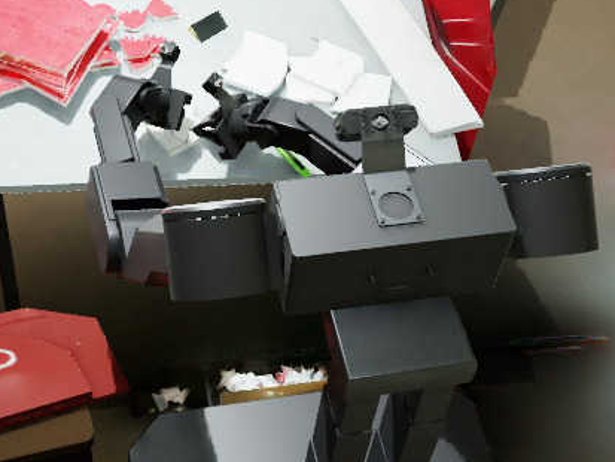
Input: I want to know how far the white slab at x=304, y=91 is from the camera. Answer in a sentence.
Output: The white slab at x=304, y=91 sits 2.13 m from the camera.
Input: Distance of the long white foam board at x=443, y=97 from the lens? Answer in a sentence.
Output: The picture puts the long white foam board at x=443, y=97 at a depth of 2.15 m.
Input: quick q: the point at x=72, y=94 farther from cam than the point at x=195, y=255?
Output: Yes.
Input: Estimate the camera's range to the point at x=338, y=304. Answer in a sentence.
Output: Seen from the camera, the point at x=338, y=304 lies at a depth of 1.39 m.
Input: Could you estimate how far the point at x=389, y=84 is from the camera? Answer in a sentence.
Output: Looking through the camera, the point at x=389, y=84 is about 2.16 m away.
